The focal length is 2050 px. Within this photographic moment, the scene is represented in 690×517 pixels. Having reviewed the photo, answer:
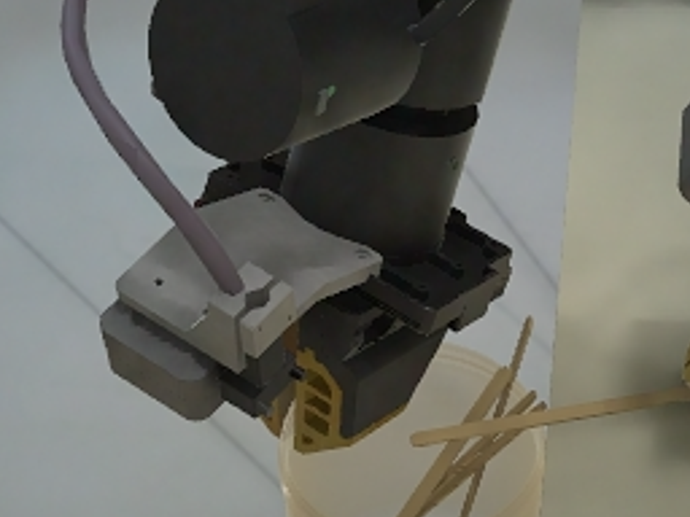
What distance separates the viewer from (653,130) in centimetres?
77.6

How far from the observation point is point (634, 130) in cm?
77.7

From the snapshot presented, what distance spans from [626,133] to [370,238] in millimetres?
153

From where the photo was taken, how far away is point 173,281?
2.107 feet

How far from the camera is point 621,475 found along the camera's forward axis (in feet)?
2.216

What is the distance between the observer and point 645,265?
28.88 inches

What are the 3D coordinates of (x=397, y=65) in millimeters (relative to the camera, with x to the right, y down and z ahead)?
(15, -56, 601)

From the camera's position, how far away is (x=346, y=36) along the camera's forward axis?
22.79 inches

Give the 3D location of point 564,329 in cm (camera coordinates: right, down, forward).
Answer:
(7.7, 2.5, 71.7)

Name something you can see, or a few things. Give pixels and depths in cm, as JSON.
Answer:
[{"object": "wooden stick", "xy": [637, 405], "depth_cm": 69.1}]

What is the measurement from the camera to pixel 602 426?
0.689 m

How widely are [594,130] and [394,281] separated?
150 mm

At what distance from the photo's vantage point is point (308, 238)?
0.662m
